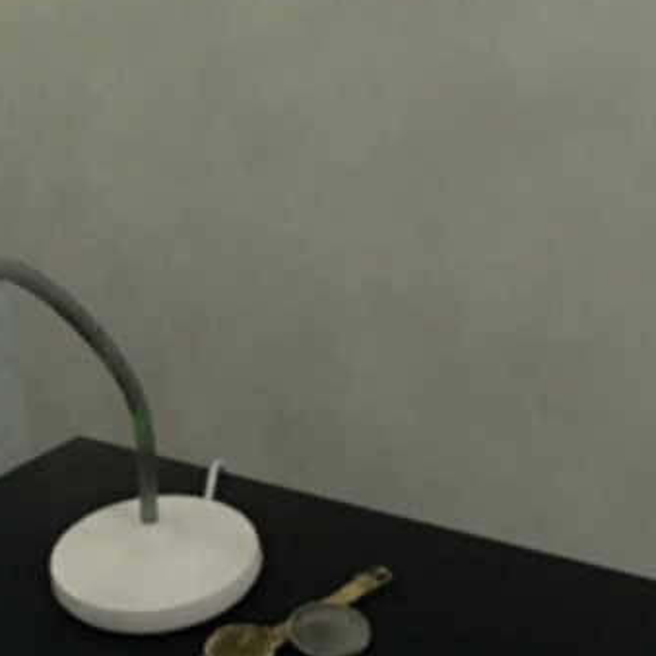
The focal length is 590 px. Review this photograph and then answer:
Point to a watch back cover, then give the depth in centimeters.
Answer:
(321, 627), 25.0 centimeters

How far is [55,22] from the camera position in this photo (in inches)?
38.64

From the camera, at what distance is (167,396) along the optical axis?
1.033 meters

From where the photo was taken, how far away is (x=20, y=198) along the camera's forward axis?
43.55 inches

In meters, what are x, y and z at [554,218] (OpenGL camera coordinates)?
(0.279, 0.149, -0.708)

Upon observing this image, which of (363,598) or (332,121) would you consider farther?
(332,121)

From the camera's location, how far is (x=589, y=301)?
706 millimetres

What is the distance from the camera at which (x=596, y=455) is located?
730 millimetres

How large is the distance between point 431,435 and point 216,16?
0.722 metres

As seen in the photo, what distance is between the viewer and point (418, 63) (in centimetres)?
74.1

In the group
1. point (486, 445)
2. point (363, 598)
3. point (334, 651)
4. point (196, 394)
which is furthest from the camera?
point (196, 394)

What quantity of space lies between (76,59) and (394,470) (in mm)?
926

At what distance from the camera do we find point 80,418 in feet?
3.785

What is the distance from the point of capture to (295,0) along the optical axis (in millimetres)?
791

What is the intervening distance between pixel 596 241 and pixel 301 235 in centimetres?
40.5

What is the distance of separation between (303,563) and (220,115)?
0.751 metres

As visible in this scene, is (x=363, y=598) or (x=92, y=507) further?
(x=92, y=507)

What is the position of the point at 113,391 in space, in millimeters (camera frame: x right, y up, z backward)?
(-413, -110, -1092)
